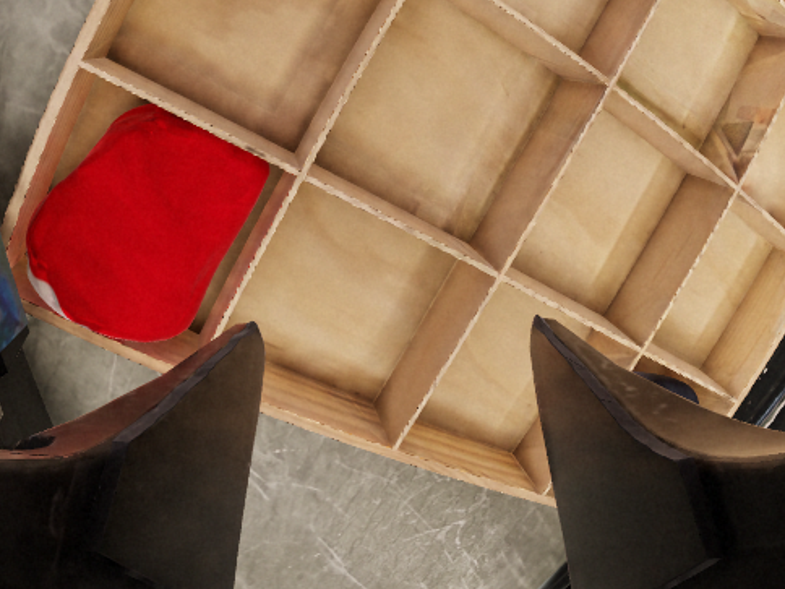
[request] To get my fingers lined up with the red folded cloth at (143, 266), which way and how far do I move sideways, in centimeters?
[reply] Left by 11.1 cm
[request] From the jaws, how far left or right is point (451, 396), in centimeters?
[reply] Right by 3.1 cm
[request] What's the depth of the red folded cloth at (143, 266) in this frame, in centimeters?
[reply] ~26.0 cm
[request] For the next grasp on point (124, 343), shift left or shift right?
[reply] Left
[request] does the tool need to go right to center on point (643, 305)
[reply] Yes
